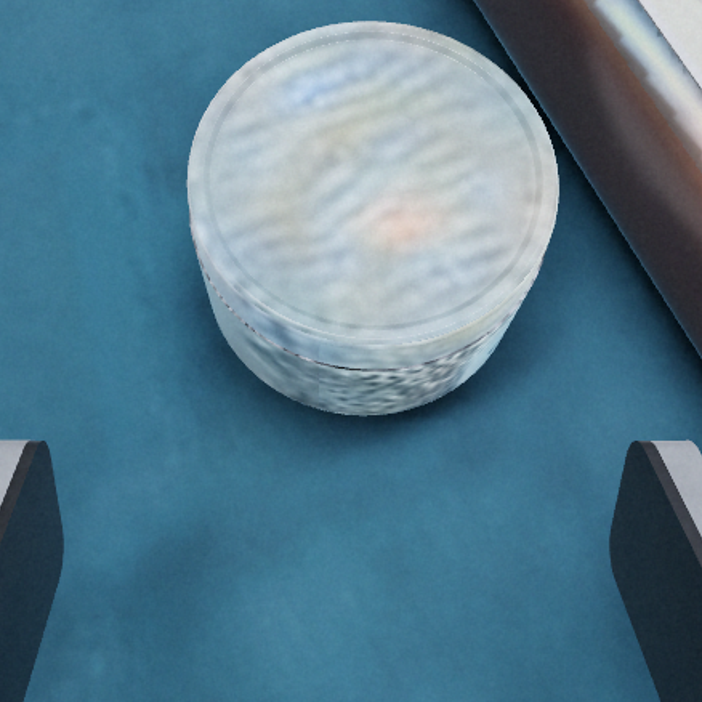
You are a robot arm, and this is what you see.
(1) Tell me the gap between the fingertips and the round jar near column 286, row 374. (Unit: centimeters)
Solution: Approx. 4.1 cm
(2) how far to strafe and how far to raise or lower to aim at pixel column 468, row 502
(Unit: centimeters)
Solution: 2.5 cm right and 3.2 cm down
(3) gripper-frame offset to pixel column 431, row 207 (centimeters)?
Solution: 1.6 cm right, 2.2 cm up and 4.2 cm forward
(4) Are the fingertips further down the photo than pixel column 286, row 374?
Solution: Yes
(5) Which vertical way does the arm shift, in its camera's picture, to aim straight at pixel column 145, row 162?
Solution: Up
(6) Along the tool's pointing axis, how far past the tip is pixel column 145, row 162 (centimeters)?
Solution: Approx. 9.0 cm
